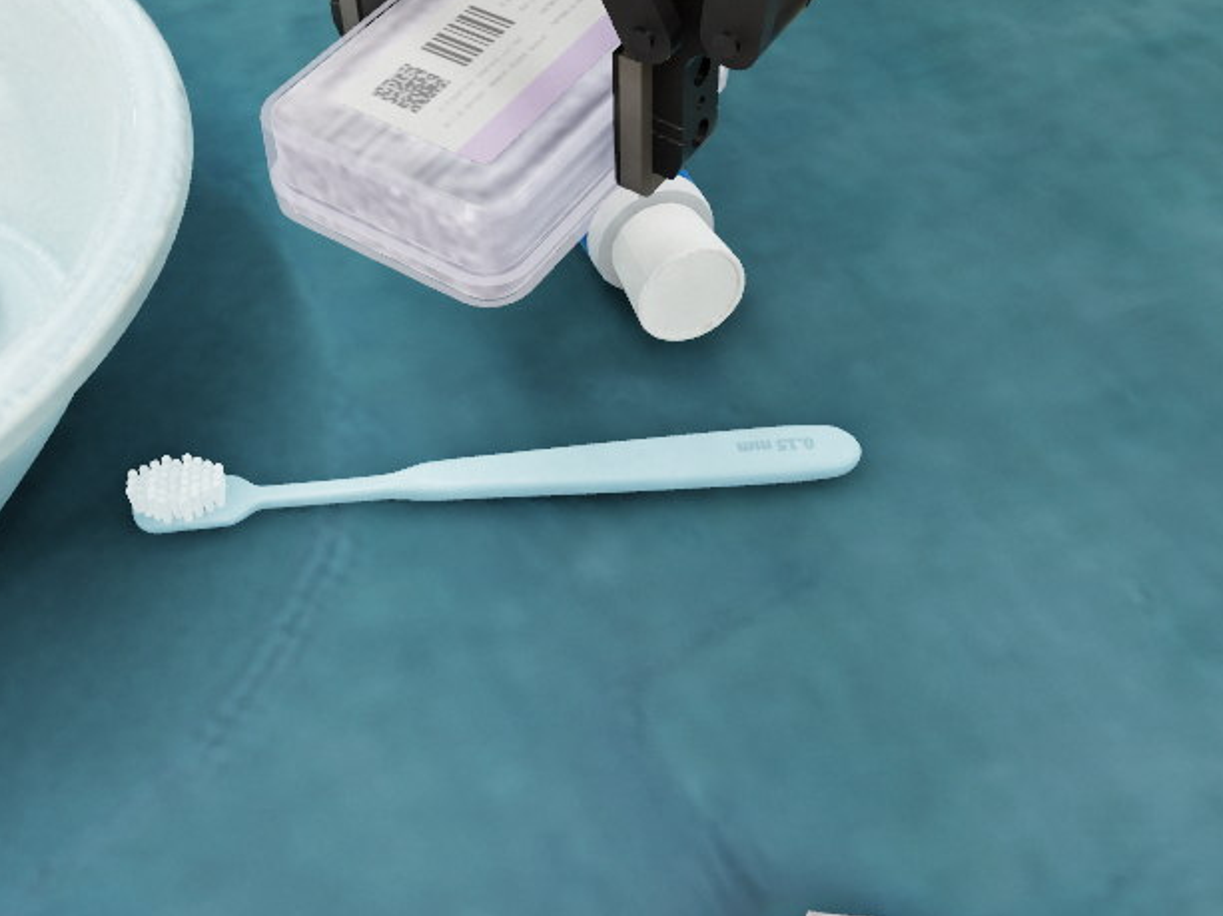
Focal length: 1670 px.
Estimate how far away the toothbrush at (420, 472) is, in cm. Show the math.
Actual span: about 18.6 cm
Edge pixels: (128, 496), (853, 438)
Apparent span = sqrt((853 - 128)^2 + (496 - 438)^2) = 727 px
Distance from the camera = focal length * actual span / apparent span = 1670 * 18.6 / 727 = 42.7 cm
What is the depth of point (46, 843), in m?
0.37
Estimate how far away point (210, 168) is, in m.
0.53
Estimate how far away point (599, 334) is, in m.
0.47
